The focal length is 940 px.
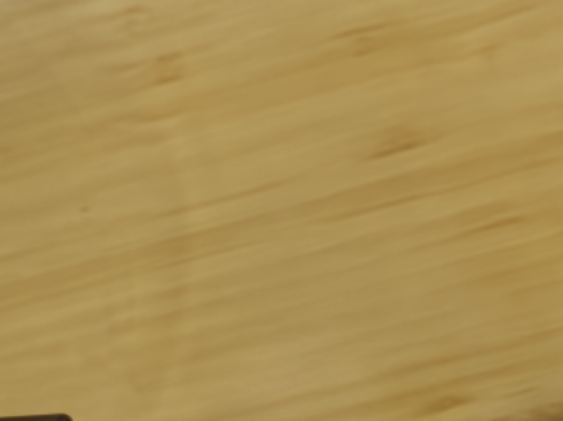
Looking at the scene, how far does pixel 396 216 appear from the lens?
29.2 cm

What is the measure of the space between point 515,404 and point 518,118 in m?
0.10

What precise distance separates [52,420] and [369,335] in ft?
0.76

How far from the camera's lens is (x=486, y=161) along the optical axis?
0.28 metres

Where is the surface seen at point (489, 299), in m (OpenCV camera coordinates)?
(0.066, 0.029, 0.296)

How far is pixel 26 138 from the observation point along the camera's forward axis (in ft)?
0.98

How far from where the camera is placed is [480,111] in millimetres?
279

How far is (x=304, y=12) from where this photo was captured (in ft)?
0.91

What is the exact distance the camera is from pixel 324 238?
297 mm

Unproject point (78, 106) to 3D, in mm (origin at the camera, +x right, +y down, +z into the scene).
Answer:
(-60, -31, 294)

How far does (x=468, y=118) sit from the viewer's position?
0.28m

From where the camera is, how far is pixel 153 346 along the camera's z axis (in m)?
0.32

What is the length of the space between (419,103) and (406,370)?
0.290 feet

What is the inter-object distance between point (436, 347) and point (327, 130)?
79 mm

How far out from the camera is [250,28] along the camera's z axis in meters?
0.28

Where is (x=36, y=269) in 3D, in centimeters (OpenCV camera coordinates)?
(-7.6, 1.8, 31.2)

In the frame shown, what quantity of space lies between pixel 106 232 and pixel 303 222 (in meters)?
0.06
